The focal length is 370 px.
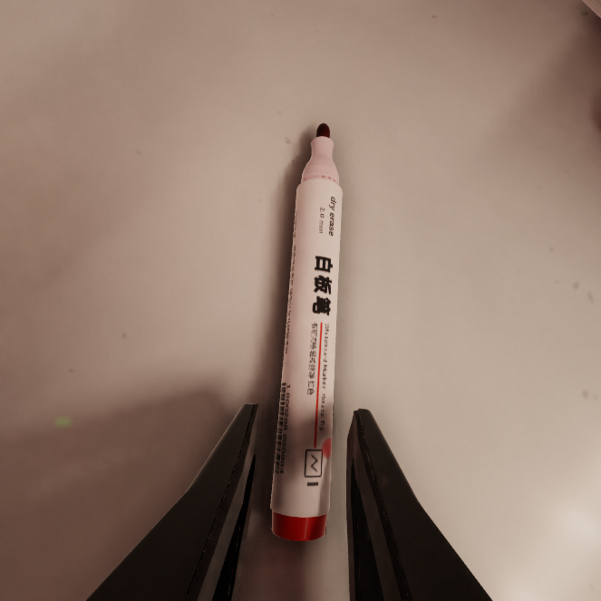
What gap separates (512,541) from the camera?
0.357 ft

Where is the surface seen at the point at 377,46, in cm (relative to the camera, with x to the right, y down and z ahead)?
(3.2, -10.6, 15.5)

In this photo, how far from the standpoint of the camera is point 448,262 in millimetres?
131

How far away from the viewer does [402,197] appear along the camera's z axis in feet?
0.45

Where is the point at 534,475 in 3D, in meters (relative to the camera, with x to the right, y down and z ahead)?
(0.074, 0.055, 0.113)

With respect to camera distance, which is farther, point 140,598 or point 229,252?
point 229,252

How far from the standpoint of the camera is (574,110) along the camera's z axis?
0.15 m

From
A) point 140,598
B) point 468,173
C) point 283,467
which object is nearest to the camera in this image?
point 140,598

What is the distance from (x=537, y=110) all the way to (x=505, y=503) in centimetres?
14.9

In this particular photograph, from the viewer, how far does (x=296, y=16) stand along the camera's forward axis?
0.521 ft

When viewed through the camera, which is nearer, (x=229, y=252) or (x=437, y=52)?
(x=229, y=252)

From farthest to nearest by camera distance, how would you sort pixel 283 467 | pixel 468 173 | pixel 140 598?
pixel 468 173 → pixel 283 467 → pixel 140 598

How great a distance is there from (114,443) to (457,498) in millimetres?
107

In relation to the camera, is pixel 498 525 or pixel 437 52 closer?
pixel 498 525

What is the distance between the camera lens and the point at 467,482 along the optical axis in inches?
4.45

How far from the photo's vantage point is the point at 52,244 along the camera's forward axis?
0.13m

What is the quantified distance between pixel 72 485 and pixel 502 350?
14.2 cm

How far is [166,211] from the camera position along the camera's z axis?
0.14m

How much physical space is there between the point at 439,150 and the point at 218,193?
0.09 meters

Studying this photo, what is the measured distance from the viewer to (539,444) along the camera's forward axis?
0.380ft

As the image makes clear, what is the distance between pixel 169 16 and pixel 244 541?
0.636 ft

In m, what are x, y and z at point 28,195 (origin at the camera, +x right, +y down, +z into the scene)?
(-0.097, -0.037, 0.137)

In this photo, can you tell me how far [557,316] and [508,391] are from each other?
0.108 ft
